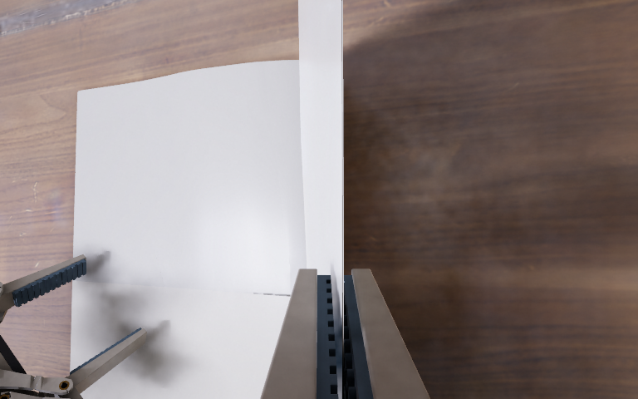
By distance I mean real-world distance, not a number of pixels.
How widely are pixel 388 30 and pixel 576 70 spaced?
0.410 feet

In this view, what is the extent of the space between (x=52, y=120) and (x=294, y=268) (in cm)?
28.4

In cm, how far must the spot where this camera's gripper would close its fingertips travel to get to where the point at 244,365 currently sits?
25.3

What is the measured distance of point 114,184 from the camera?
1.218 feet

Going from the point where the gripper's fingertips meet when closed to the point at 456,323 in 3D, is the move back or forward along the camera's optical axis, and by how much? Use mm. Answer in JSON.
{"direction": "forward", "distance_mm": 184}

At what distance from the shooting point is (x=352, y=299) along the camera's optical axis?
8.3 cm

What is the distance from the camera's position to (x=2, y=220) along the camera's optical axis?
1.375 ft

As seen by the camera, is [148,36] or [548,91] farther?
[148,36]

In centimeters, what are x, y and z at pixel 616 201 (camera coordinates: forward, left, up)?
(25.5, -17.9, -0.1)

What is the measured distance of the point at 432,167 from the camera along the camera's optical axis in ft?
0.95

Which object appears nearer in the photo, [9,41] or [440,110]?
[440,110]

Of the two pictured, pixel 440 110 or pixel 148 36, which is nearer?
pixel 440 110

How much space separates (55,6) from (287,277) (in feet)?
1.16

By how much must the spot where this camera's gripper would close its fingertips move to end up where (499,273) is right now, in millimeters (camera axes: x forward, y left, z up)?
(177, -113, -21)

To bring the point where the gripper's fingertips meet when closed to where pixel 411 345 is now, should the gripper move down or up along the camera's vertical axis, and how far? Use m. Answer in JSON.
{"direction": "down", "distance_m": 0.073}

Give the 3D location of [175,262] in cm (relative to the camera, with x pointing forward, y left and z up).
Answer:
(34.4, 11.7, -5.1)

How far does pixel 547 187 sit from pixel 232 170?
22.0 centimetres

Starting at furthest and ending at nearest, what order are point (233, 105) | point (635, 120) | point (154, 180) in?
point (154, 180), point (233, 105), point (635, 120)

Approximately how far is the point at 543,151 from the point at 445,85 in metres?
0.08

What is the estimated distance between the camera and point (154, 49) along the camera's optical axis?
0.37m

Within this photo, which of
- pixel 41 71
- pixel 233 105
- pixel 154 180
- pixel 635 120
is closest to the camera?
pixel 635 120

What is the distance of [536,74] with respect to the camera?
27.2cm

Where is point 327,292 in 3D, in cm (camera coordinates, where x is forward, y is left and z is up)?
(8.8, -0.2, -1.9)

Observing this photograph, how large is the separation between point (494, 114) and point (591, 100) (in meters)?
0.06

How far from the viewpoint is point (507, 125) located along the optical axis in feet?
0.91

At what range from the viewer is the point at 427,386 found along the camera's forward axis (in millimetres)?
284

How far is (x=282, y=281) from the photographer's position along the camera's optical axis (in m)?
0.31
